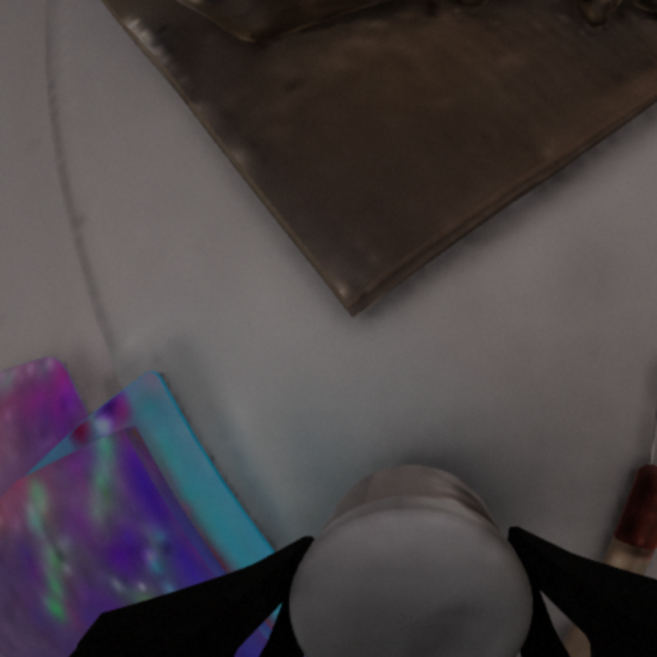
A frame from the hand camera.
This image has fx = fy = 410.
the surface at 303,71 distance to camera: 161 millimeters.
3D distance between the brown sculpture at pixel 432,37 and the surface at 436,202: 88 millimeters.
Euclidean the surface at 303,71–the surface at 515,529: 194 millimeters.
the brown sculpture at pixel 432,37 camera depth: 154 millimeters.
sensor-to-surface at 436,202 distance: 144 millimeters.
